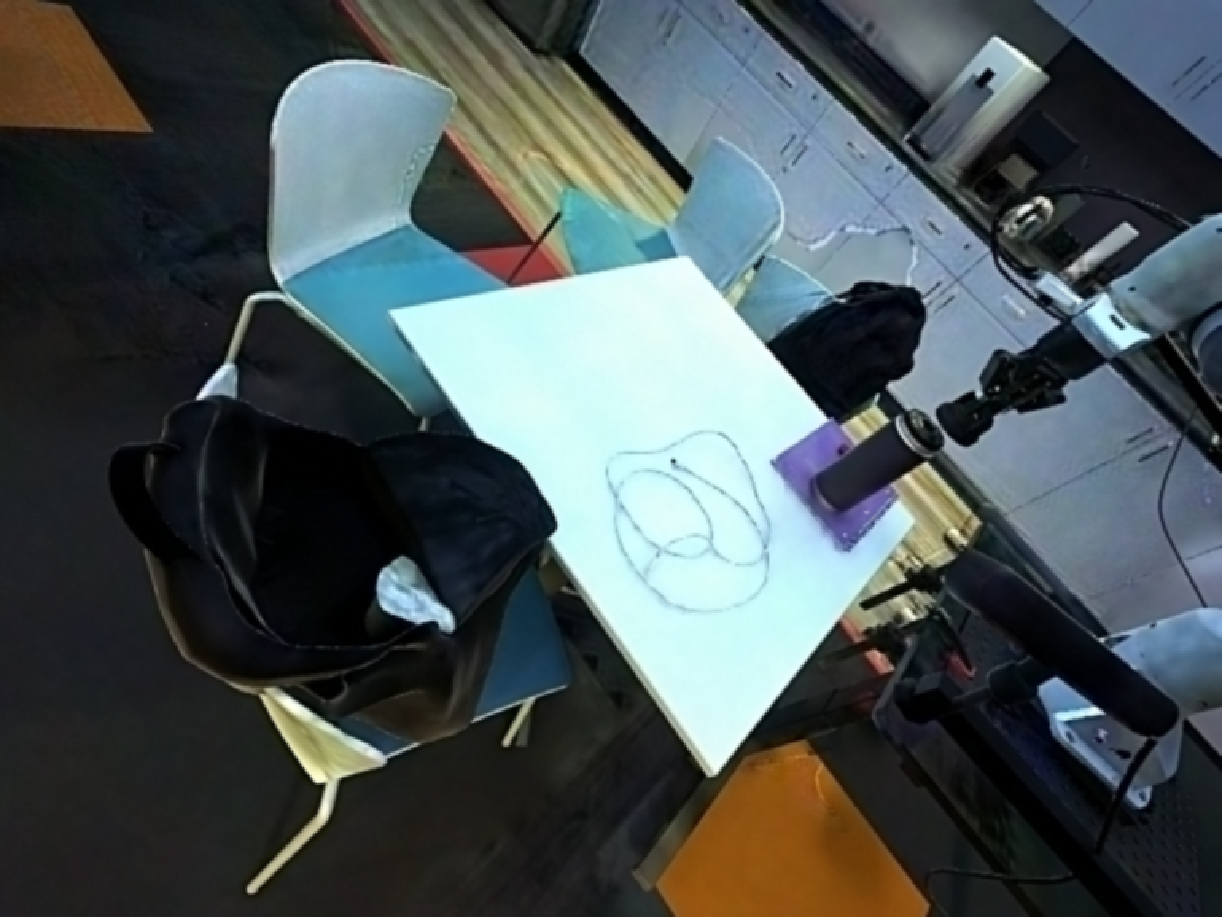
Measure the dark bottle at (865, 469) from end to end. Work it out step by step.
Actual size: about 20.5 cm
Edges: (816, 502), (913, 437)
Apparent size = sqrt((913 - 816)^2 + (502 - 437)^2) = 117 px
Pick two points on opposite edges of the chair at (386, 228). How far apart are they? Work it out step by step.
Actual size: about 57.2 cm
Edges: (359, 364), (417, 75)
Apparent size = sqrt((417 - 359)^2 + (364 - 75)^2) = 295 px
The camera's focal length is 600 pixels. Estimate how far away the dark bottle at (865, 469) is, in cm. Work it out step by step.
Depth = focal length * actual size / apparent size = 600 * 20.5 / 117 = 105.1 cm
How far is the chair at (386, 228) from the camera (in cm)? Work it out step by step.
Depth = focal length * actual size / apparent size = 600 * 57.2 / 295 = 116.3 cm
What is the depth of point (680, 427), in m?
1.039
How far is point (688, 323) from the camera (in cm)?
122.7
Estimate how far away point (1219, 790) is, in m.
1.028
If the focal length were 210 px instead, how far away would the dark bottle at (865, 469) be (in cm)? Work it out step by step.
Depth = focal length * actual size / apparent size = 210 * 20.5 / 117 = 36.8 cm
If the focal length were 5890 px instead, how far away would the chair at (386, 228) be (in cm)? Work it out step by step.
Depth = focal length * actual size / apparent size = 5890 * 57.2 / 295 = 1142.1 cm
